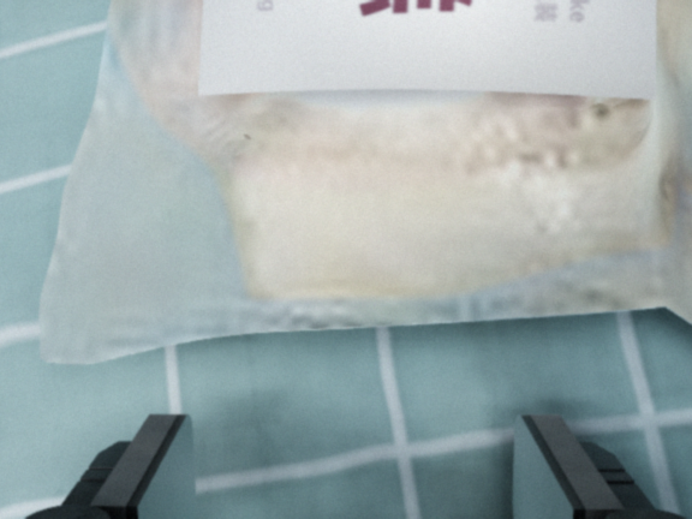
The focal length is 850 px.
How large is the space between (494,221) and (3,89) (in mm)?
133

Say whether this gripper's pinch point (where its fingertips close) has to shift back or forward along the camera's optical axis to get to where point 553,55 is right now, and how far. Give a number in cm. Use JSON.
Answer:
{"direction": "back", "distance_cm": 3.0}

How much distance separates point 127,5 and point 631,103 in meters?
0.083

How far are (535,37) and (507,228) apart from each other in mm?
37

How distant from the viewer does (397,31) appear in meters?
0.125

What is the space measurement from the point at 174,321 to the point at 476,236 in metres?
0.055

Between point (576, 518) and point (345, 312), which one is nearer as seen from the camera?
point (576, 518)

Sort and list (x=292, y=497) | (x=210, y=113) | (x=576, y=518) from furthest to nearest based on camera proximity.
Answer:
(x=292, y=497) → (x=210, y=113) → (x=576, y=518)

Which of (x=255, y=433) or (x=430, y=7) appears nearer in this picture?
(x=430, y=7)

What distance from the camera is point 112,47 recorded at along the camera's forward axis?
14.0 cm

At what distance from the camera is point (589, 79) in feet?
0.381

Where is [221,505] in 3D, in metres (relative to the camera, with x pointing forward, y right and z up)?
(0.169, -0.025, -0.049)

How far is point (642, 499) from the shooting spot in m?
0.123

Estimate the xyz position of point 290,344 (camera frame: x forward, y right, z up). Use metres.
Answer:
(0.174, -0.012, -0.017)

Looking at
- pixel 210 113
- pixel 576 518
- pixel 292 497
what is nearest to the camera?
pixel 576 518

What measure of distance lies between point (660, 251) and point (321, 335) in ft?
0.217

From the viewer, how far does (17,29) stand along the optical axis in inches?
8.42

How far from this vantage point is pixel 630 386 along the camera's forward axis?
15.8cm

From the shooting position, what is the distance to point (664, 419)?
0.508 feet

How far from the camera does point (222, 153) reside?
15.6 centimetres

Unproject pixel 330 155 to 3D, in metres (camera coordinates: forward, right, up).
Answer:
(0.153, -0.003, 0.019)

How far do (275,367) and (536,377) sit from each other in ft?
0.170

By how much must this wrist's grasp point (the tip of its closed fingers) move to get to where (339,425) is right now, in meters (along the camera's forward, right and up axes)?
(0.019, -0.002, 0.004)

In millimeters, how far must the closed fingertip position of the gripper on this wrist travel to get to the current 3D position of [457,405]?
26

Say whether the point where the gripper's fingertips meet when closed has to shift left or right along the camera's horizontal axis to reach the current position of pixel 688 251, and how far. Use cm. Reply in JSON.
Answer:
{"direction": "right", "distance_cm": 5.8}

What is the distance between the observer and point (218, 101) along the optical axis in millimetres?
143

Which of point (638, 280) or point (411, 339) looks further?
point (411, 339)
